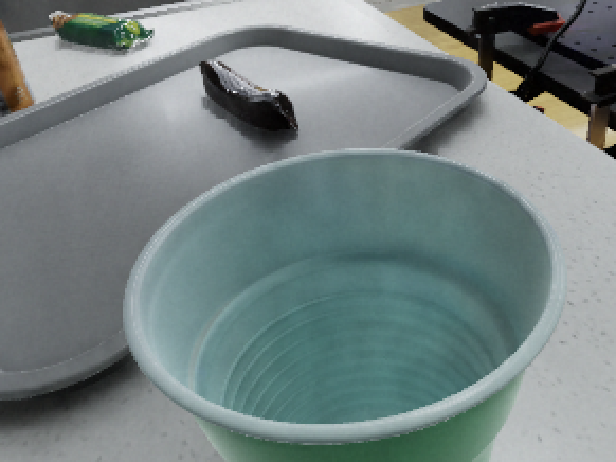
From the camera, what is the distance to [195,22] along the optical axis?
0.713 meters

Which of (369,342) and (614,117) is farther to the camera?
(614,117)

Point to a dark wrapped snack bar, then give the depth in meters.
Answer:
[263, 107], 0.423 meters

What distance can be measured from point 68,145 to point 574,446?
41.2 cm

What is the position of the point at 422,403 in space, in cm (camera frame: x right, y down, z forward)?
(3.9, 5.9, 19.4)

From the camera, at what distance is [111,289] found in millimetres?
315

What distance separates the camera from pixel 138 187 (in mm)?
400

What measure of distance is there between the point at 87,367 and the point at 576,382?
0.664 feet

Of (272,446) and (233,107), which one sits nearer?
(272,446)

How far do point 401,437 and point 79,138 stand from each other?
0.440m

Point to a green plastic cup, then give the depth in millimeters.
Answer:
[363, 308], 183 millimeters

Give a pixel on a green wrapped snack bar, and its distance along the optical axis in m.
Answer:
(102,28), 0.649 m

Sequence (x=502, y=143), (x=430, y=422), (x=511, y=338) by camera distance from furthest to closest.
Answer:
1. (x=502, y=143)
2. (x=511, y=338)
3. (x=430, y=422)

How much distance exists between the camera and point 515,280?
5.40 inches

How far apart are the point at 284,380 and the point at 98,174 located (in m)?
0.288

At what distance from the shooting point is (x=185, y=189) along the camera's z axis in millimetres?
390

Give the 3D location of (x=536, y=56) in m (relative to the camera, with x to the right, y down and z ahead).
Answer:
(0.243, -0.185, 0.599)

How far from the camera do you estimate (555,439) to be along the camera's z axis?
0.683ft

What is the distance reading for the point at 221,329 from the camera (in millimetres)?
158

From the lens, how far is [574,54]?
57.0 cm
